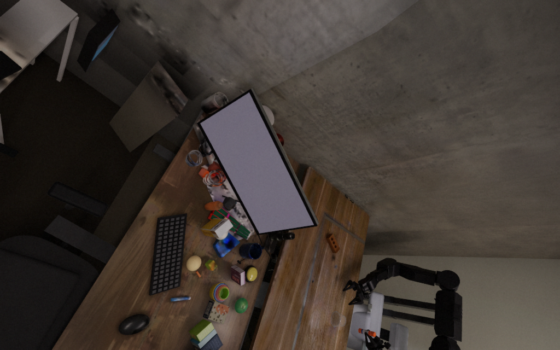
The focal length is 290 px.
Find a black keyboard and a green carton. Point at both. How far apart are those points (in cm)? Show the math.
Black keyboard: at (169, 258), depth ~ 125.8 cm
Green carton: at (204, 324), depth ~ 128.1 cm
Difference across the image ~ 33.1 cm
Depth difference = 128.1 - 125.8 = 2.3 cm
Total distance = sqrt(difference across the image**2 + depth difference**2) = sqrt(33.1**2 + 2.3**2) = 33.2 cm
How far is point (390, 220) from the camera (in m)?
2.235
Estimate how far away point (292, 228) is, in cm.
131.1
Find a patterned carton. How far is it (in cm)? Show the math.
Pixel: (221, 309)
Edges: (206, 308), (226, 315)
Apparent size = sqrt((226 - 206)**2 + (315 - 308)**2) = 21 px
Physical size ~ 10.2 cm
Depth = focal length * physical size / apparent size = 290 * 10.2 / 21 = 140.9 cm
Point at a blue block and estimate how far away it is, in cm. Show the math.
Pixel: (221, 247)
Edges: (215, 251), (233, 236)
Apparent size = sqrt((233 - 215)**2 + (251 - 236)**2) = 23 px
Physical size ~ 11.2 cm
Depth = focal length * physical size / apparent size = 290 * 11.2 / 23 = 141.2 cm
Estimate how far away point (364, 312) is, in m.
2.159
